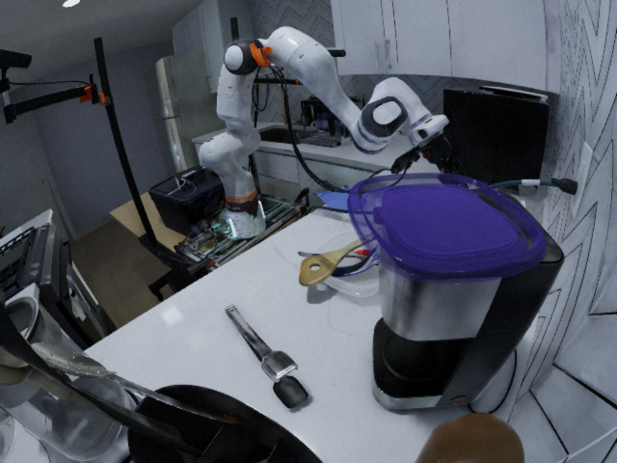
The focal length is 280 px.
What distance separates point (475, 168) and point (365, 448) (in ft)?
2.982

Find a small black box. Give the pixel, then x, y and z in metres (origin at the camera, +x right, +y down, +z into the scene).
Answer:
(192, 175), at (-0.471, -0.229, 1.046)

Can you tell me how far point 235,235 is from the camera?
100.2cm

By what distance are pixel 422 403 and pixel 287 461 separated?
0.597 ft

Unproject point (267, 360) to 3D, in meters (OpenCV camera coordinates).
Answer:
(-0.053, 0.165, 0.328)

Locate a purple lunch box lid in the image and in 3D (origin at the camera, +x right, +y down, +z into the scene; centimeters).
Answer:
[443, 245], at (10.0, 1.0, 18.8)

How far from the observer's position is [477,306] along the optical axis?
0.187m

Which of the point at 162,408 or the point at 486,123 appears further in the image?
the point at 486,123

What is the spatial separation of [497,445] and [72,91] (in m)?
0.839

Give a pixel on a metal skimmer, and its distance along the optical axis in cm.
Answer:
(80, 363), 17.4 cm

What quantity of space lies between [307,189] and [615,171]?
1.118 metres

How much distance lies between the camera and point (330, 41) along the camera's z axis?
1604 mm

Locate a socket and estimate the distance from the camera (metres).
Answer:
[577, 196], 0.306 metres

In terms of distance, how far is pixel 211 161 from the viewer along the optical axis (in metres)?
0.804

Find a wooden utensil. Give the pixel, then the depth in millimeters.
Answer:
(327, 260), 522 millimeters

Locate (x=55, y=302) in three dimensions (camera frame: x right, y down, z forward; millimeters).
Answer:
(-934, 262, 702)

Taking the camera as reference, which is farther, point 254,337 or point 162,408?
point 254,337

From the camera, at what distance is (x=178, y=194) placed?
102.6cm

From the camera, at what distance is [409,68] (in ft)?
3.534

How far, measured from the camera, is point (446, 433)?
116 mm

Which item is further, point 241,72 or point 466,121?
point 466,121

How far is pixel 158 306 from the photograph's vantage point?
0.525m
